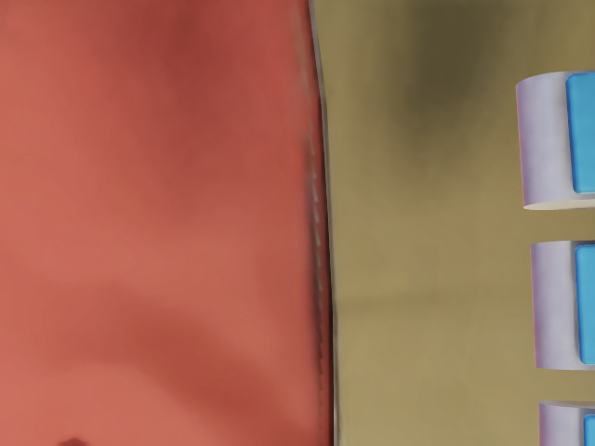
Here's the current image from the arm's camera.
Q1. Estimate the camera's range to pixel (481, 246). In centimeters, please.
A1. 26.5 cm

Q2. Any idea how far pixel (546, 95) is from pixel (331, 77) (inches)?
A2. 4.5 in

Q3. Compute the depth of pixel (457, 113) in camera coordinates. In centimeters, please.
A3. 26.1 cm

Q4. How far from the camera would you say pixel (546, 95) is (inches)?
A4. 5.2 in

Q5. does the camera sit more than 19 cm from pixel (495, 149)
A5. yes

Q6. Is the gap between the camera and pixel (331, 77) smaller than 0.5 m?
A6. yes

